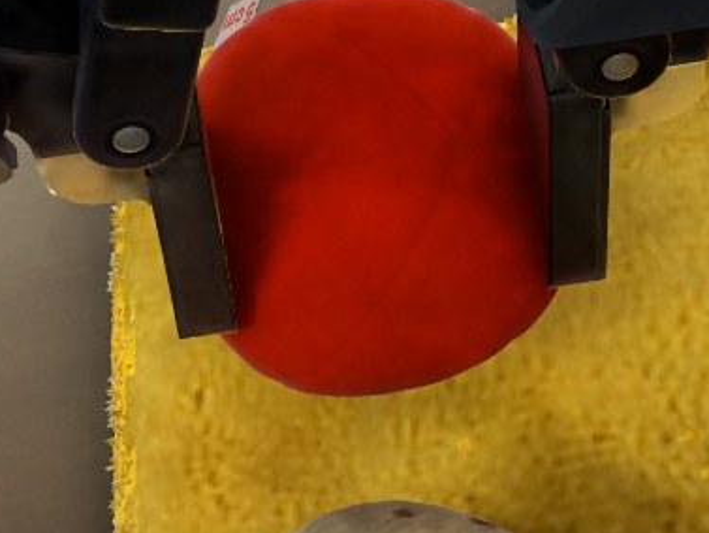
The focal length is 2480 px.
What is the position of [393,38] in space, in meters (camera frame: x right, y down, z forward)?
(0.005, -0.028, 0.303)

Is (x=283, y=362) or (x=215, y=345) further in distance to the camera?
(x=215, y=345)

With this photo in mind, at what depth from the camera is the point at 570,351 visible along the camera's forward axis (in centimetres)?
35.5

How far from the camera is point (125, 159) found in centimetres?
27.3

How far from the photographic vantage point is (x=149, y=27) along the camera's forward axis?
0.824ft

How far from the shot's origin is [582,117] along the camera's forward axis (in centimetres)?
28.2

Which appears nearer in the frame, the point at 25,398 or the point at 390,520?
the point at 390,520

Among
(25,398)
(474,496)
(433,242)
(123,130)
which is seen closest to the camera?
(123,130)

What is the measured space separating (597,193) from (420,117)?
2.3 centimetres

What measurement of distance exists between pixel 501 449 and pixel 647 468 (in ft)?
0.074

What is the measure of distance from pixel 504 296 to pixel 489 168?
0.66 inches

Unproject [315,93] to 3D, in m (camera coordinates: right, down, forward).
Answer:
(-0.005, -0.021, 0.300)

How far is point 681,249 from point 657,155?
1.7 centimetres

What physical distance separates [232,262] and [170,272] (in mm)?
11

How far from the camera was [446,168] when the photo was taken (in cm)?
29.8

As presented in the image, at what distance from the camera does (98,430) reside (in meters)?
0.387

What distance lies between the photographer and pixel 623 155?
373 mm

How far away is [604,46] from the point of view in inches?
10.58

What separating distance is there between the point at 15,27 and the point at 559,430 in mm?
116

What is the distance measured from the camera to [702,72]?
28.3 centimetres

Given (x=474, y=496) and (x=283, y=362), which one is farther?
(x=474, y=496)

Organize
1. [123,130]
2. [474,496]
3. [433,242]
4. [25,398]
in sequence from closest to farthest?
[123,130]
[433,242]
[474,496]
[25,398]

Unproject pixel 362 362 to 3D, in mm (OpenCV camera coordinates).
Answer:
(1, 12, 309)
